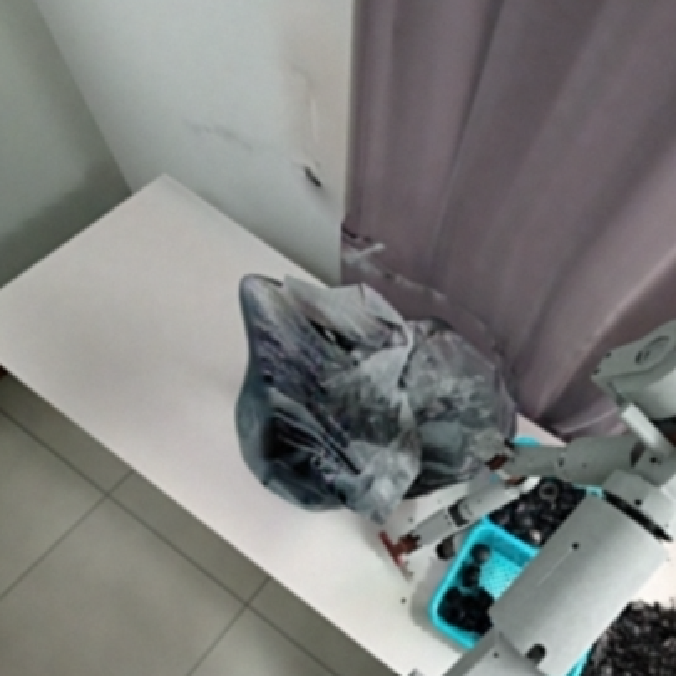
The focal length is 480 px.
Work out how far the point at (x=236, y=226) is from the camera's viewpoint. Tell me briefly. 1299mm.
What is the depth value of the point at (x=297, y=37)? Answer in a sentence. I'd say 984mm.
Estimate, in the real 3D scene, the distance from the point at (x=633, y=633) to the point at (x=307, y=245). Tell me briefly. About 1197mm.
Work out how far the point at (x=409, y=460) is from the camera's viewpoint. Answer in a sentence. The point at (x=409, y=460) sits about 776mm away.
Depth reading at the point at (x=633, y=633)? Tell me briefly. 708mm or so.
The point at (x=261, y=136) is how far from the camera? Tell me briefly. 1240mm, roughly.
how far the point at (x=236, y=226) from the point at (x=405, y=546)
Answer in a sentence. I'd say 870mm.
